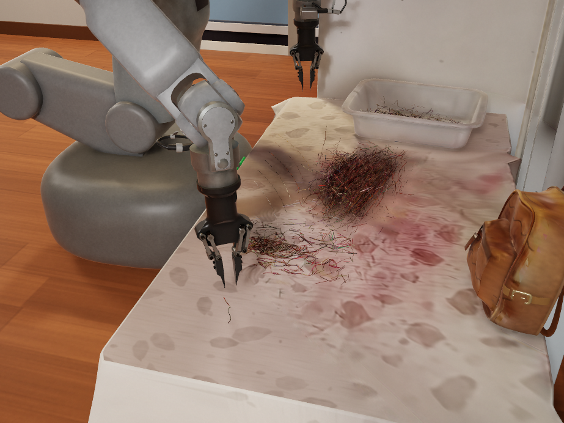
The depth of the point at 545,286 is 0.91 m.
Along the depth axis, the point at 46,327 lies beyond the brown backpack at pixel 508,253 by 0.51 m.
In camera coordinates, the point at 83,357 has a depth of 1.35 m.
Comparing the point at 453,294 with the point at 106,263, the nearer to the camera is the point at 453,294.
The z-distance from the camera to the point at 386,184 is 1.40 m.
